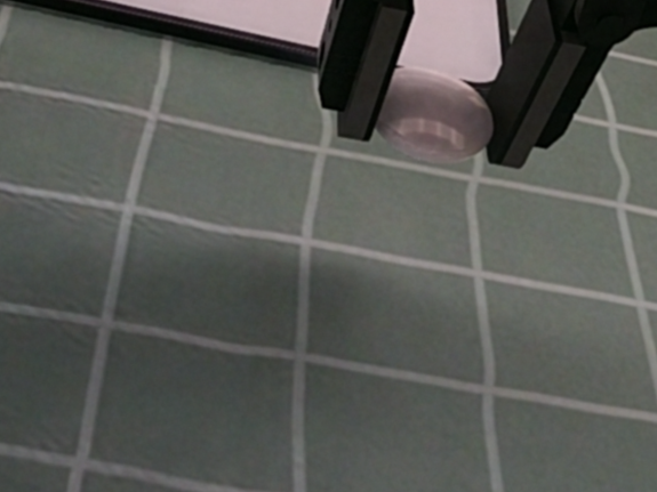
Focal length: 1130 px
**farther from camera: the point at (x=562, y=43) or the point at (x=174, y=22)? Answer in a sentence.**
Of the point at (x=562, y=43) and the point at (x=174, y=22), the camera is farther from the point at (x=174, y=22).

**From the camera, how far is the point at (x=442, y=107)? (in meters) Answer in a sentence.**
Along the camera's viewing axis, the point at (x=442, y=107) is 0.253 meters out.

**How far does the camera sit from the point at (x=551, y=127)? (in meters) Answer in a sentence.**
Measured from the camera, the point at (x=551, y=127) is 0.251 meters away.

**Guess how far the small white disc at (x=434, y=122) is from the lens. (in meters) Answer in a sentence.**
From the viewpoint of this photo, the small white disc at (x=434, y=122) is 0.251 meters away.

**Camera distance of the point at (x=135, y=9)? (in meters) Answer in a sentence.**
The distance between the lens and the point at (x=135, y=9) is 0.338 meters.

